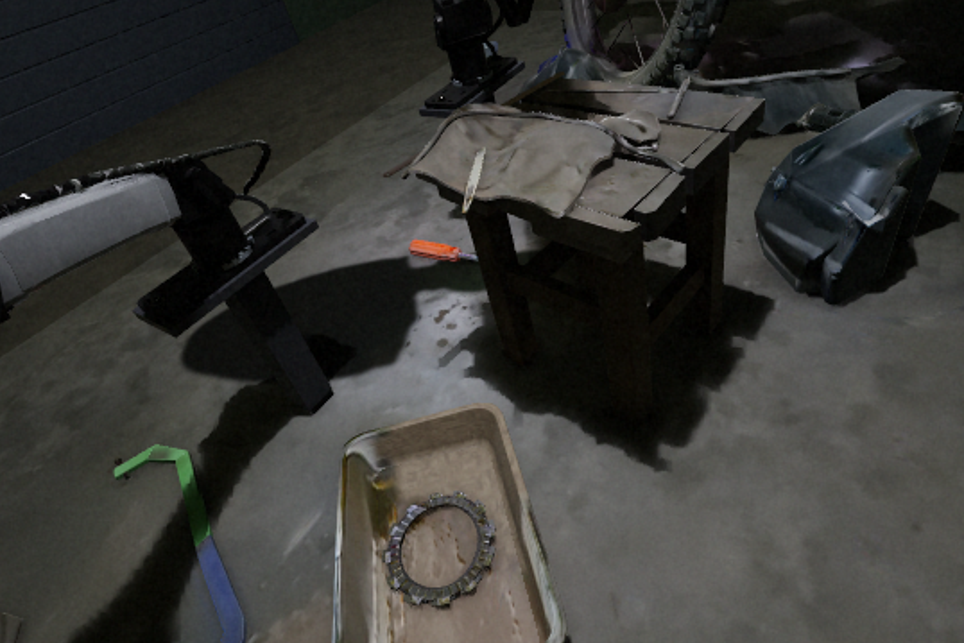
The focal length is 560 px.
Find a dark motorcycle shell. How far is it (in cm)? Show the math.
Pixel: (887, 156)
Opposite edges: (804, 293), (884, 98)
Span in pixels = sqrt((884 - 804)^2 + (293 - 98)^2) = 211 px
True span: about 27.4 cm
Depth = focal length * true span / span in pixels = 560 * 27.4 / 211 = 72.7 cm
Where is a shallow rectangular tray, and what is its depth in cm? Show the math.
Pixel: (524, 638)
Opposite edges: (335, 574), (539, 527)
Span in pixels = sqrt((539 - 335)^2 + (574 - 527)^2) = 209 px
True span: about 20.5 cm
Depth = focal length * true span / span in pixels = 560 * 20.5 / 209 = 54.9 cm
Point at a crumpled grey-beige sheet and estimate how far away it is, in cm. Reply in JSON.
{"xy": [542, 171], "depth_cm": 53.2}
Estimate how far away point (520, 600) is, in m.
0.554
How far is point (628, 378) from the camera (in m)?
0.631
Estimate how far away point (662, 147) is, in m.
0.542
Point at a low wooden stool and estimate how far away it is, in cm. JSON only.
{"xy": [620, 228], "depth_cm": 45.1}
